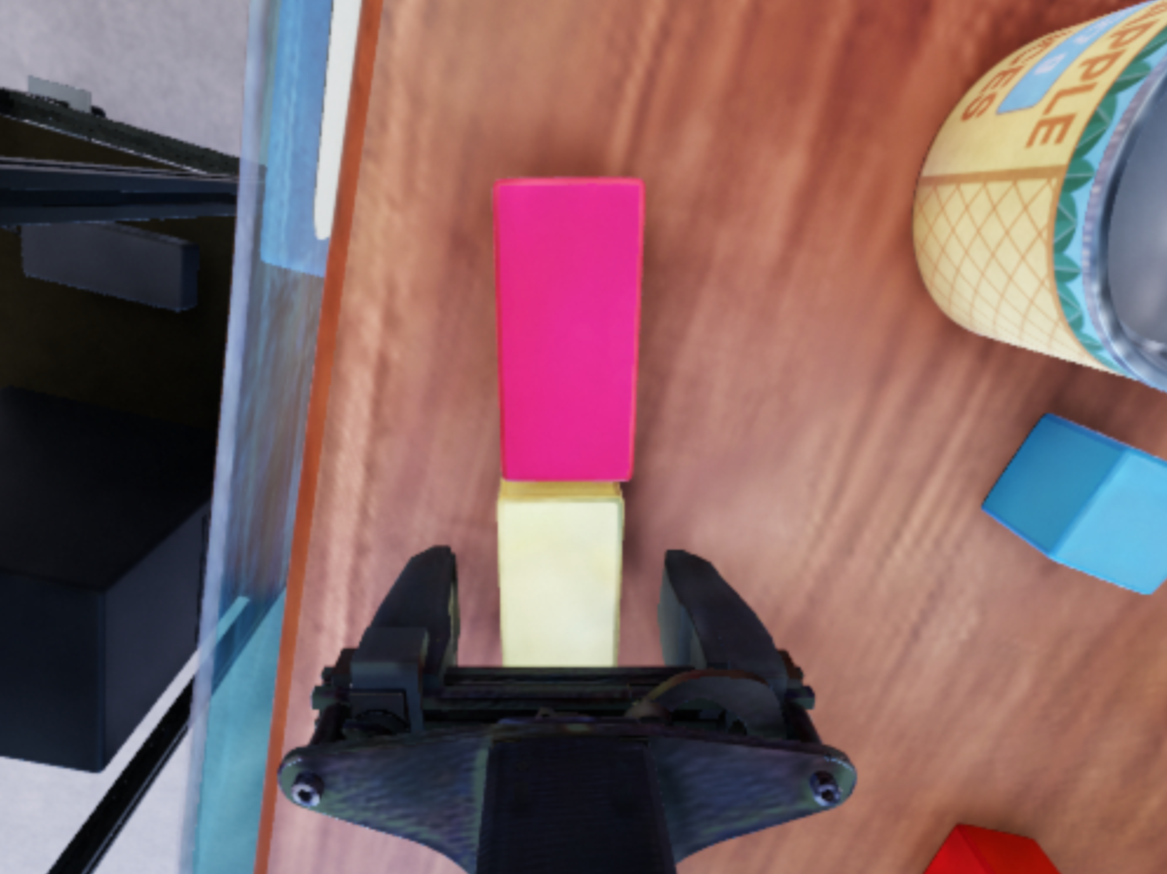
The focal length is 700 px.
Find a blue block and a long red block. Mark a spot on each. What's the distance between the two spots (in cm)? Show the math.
Blue block: pixel (1067, 503), depth: about 16.2 cm
Long red block: pixel (550, 433), depth: about 15.0 cm
Offset in the image plane: about 12.0 cm
Depth offset = 16.2 - 15.0 = 1.2 cm
Straight-line distance = sqrt(offset in the image plane^2 + depth offset^2) = sqrt(12.0^2 + 1.2^2) = 12.1 cm
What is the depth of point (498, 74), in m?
0.15
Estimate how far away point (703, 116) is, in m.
0.15
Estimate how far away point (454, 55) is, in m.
0.15
